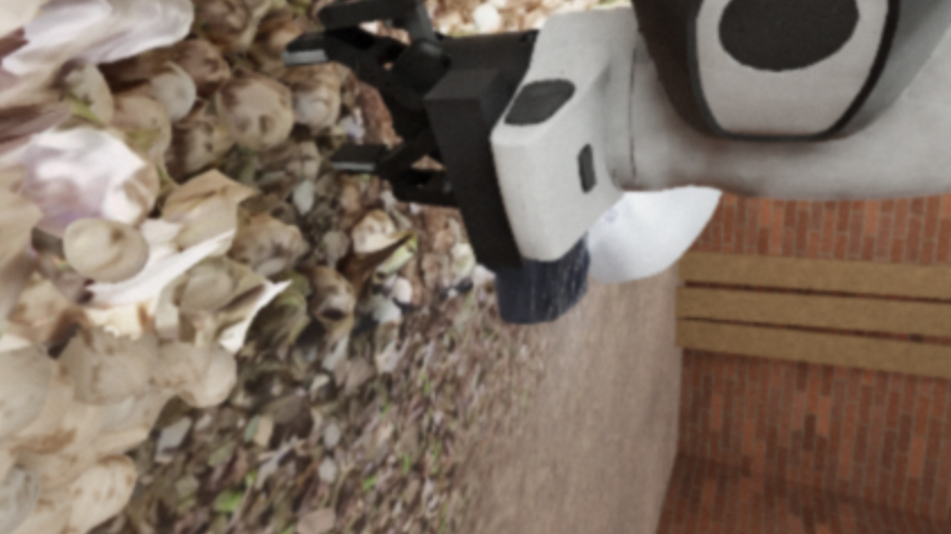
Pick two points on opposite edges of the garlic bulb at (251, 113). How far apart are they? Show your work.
Actual span ≈ 4.5 cm
Edge pixels: (238, 141), (266, 85)
Span in the image = √((266 - 238)² + (141 - 85)²) = 63 px
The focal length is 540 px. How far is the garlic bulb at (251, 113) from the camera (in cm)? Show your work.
Distance from the camera = focal length × actual span / span in the image = 540 × 4.5 / 63 = 38.6 cm
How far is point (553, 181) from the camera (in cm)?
21.0
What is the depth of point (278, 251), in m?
0.354
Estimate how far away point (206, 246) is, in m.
0.209
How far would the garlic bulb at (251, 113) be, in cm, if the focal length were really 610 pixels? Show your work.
Distance from the camera = focal length × actual span / span in the image = 610 × 4.5 / 63 = 43.6 cm
